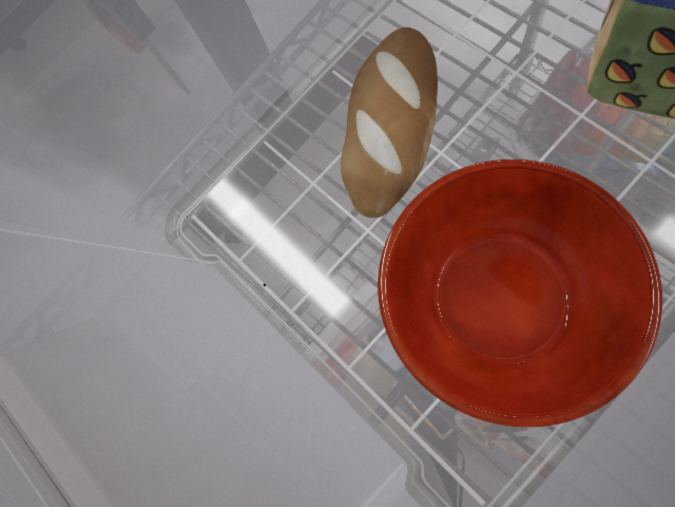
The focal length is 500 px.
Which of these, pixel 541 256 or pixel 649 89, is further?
pixel 541 256

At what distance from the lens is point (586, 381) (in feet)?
0.953

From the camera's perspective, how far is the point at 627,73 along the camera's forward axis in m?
0.267

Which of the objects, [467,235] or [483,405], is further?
[467,235]

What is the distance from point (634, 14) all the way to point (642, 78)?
4.3 cm

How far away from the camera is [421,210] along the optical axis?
0.321 metres

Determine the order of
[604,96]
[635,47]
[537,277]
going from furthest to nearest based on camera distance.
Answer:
1. [537,277]
2. [604,96]
3. [635,47]

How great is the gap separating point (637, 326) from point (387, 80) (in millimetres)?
217

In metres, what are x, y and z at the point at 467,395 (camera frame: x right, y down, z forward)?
(0.077, 0.084, 0.296)

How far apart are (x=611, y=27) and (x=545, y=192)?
103mm

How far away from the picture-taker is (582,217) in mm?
317

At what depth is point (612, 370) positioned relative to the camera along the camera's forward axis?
282mm

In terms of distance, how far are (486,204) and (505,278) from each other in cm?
5.3

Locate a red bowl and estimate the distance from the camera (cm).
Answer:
(465, 288), 34.8 cm

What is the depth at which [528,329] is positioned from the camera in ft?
1.097

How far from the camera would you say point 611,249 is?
0.308 metres

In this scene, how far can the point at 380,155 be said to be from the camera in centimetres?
33.1

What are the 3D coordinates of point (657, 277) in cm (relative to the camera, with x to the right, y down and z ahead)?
(18.0, 1.3, 28.1)
